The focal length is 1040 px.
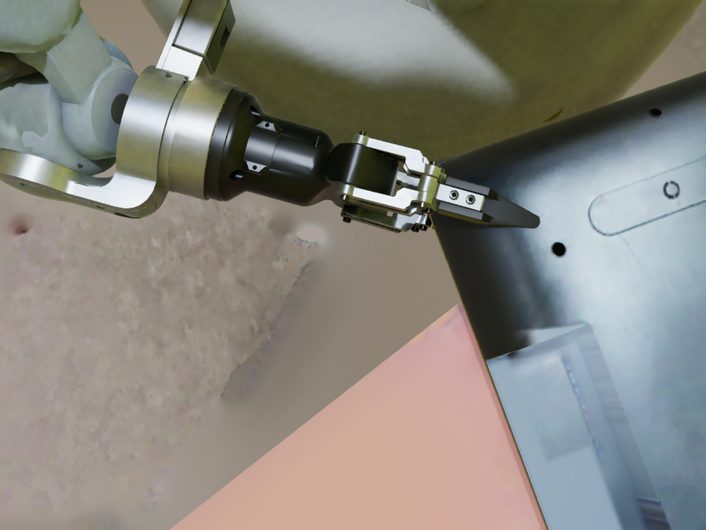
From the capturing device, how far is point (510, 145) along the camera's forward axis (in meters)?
0.643

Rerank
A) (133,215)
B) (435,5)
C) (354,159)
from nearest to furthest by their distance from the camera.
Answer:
1. (354,159)
2. (133,215)
3. (435,5)

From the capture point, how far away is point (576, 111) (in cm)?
93.3

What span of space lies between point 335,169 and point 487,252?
0.338 ft

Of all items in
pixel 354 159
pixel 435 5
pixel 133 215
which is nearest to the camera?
pixel 354 159

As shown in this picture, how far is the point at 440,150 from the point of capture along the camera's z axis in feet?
3.024

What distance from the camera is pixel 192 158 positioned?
616 mm

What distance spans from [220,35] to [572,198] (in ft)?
0.790

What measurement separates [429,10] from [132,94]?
0.378m

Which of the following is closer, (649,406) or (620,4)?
(649,406)

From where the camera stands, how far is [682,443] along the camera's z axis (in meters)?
0.610

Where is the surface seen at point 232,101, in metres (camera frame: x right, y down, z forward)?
(-0.072, -0.098, 0.624)

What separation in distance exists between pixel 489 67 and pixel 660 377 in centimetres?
38.9

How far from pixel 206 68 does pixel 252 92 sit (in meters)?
0.292

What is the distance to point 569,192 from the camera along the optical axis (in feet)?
2.042

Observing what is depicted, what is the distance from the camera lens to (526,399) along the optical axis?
2.084ft

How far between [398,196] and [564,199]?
0.103 meters

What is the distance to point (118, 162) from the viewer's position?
2.051 feet

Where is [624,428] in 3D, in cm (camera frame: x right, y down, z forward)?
(16.1, 9.7, 61.7)

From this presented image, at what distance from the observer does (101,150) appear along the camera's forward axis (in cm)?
63.0

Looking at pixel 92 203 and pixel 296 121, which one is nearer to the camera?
pixel 92 203

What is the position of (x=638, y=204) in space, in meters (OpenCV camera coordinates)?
(0.172, -0.036, 0.626)

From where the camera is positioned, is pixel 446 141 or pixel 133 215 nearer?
pixel 133 215
